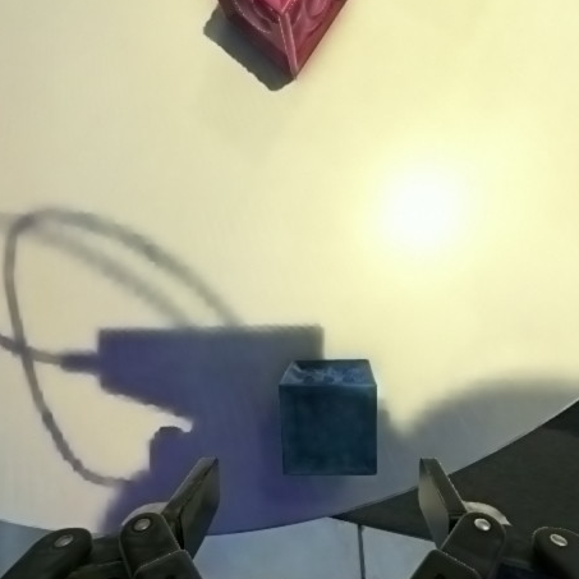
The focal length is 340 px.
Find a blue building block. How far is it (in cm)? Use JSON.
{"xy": [339, 414], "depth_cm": 19.0}
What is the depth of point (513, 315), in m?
0.231
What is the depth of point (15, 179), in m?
0.223
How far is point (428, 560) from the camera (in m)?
0.081
